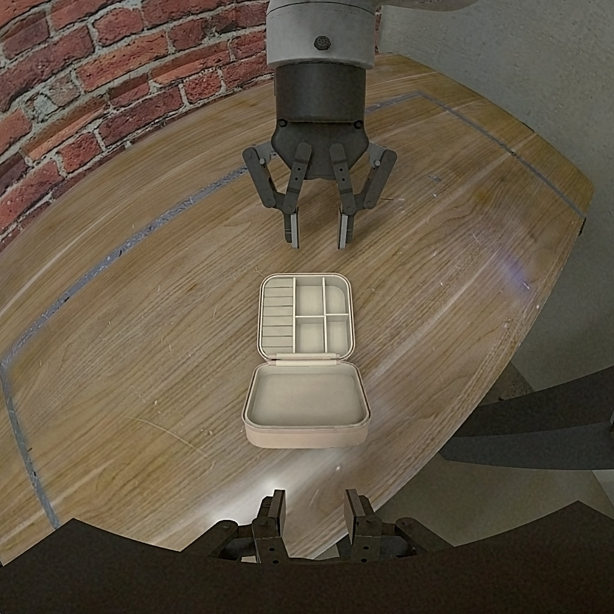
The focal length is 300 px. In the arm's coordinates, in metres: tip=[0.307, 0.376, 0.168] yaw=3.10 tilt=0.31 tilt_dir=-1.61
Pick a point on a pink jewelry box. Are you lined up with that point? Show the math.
Pink jewelry box: pixel (297, 341)
Spot straight below the gripper: (312, 478)
Error right in the image ≈ -0.016 m
Error up in the image ≈ 0.146 m
Image right, in the arm's axes = (cos(yaw), sin(yaw)) = (cos(3.10), sin(3.10)) = (-0.999, 0.042)
Image up, in the arm's axes = (-sin(yaw), cos(yaw)) = (-0.042, -0.999)
Move = error right × image right + error up × image up = -0.016 × (-0.999, 0.042) + 0.146 × (-0.042, -0.999) = (0.010, -0.147) m
Goal = tip + move = (0.307, 0.376) + (0.010, -0.147) = (0.317, 0.229) m
Distance to move = √(0.010² + (-0.147)²) = 0.147 m
Lined up (within 0.02 m)? 0.147 ≥ 0.02, so no
